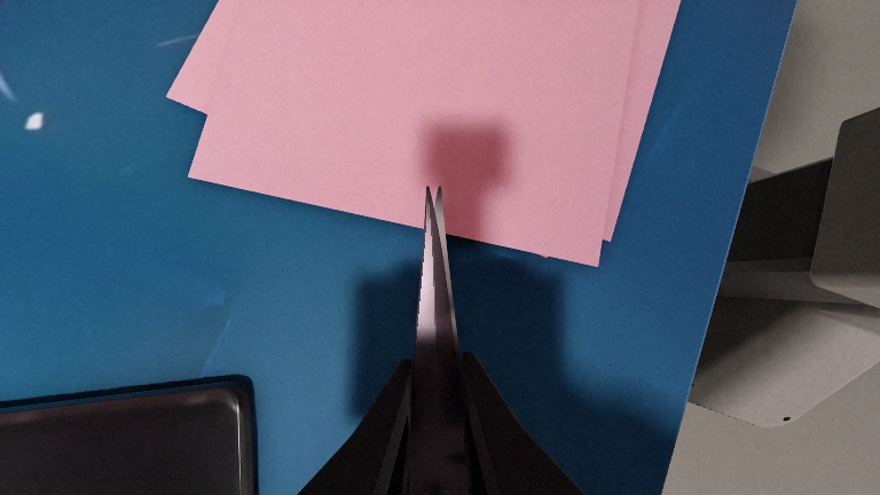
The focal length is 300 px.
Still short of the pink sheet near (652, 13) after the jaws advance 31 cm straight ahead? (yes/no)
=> No
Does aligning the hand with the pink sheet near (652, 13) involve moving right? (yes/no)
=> Yes
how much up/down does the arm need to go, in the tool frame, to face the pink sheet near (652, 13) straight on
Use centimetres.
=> 12.1 up
